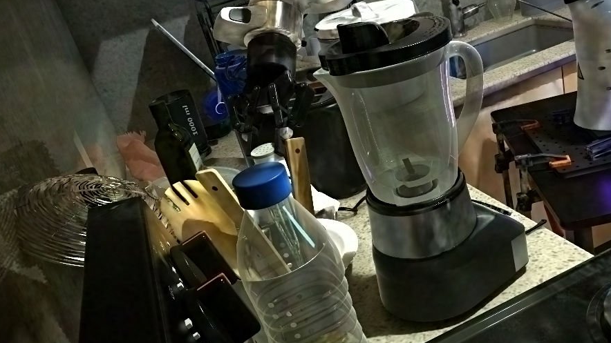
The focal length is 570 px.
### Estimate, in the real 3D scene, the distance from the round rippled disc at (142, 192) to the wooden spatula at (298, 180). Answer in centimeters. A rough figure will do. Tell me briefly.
~17 centimetres

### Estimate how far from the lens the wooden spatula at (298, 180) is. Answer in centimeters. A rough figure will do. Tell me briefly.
The camera is 64 centimetres from the wooden spatula at (298, 180).

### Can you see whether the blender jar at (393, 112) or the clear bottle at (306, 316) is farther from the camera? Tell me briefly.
The blender jar.

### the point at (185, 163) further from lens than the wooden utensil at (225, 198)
yes

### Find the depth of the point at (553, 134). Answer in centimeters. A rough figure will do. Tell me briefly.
I'd say 121 centimetres.

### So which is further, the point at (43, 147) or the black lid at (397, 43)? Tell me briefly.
That would be the point at (43, 147).

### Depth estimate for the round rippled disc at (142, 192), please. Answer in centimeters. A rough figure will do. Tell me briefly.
Maybe 60 centimetres.

